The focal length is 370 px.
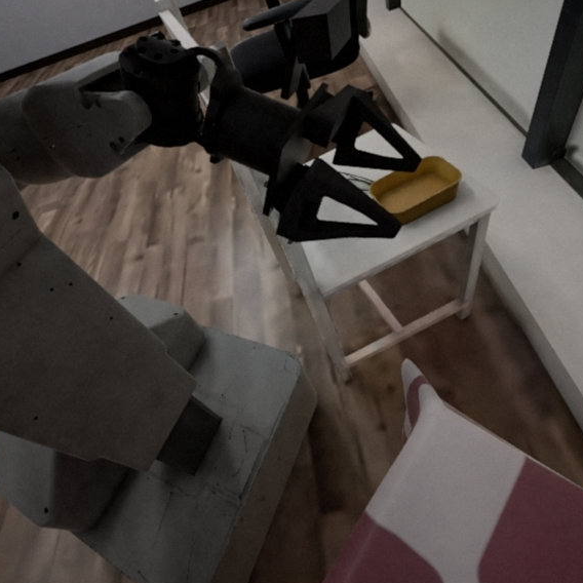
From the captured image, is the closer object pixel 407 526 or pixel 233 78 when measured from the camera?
pixel 407 526

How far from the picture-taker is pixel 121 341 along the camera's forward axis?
0.505m

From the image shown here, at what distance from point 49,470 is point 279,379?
45.6cm

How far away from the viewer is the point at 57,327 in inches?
16.56

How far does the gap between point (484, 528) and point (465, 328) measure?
37.69 inches

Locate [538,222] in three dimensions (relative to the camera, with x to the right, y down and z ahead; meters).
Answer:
(0.725, -0.205, 1.096)

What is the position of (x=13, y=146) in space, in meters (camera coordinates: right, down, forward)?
(-0.300, -0.157, 0.390)

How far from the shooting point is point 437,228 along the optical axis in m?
0.718

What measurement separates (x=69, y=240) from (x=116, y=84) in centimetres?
172.2

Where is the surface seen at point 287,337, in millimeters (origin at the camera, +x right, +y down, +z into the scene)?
(-12, 143, 1178)

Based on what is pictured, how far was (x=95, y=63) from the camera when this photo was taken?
32.3 centimetres

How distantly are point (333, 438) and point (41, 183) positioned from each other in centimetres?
84.1

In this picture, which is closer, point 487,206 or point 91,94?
point 91,94

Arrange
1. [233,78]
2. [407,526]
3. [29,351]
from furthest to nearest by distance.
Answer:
[29,351]
[233,78]
[407,526]

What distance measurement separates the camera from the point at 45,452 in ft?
2.217

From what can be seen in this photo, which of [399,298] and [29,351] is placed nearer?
[29,351]

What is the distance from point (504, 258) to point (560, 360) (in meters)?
0.315

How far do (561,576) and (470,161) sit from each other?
4.538 feet

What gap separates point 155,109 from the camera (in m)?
0.287

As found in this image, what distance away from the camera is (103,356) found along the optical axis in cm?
48.4

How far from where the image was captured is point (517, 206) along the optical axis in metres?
1.146

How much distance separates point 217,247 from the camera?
58.98 inches

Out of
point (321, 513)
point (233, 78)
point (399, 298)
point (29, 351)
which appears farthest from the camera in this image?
point (399, 298)
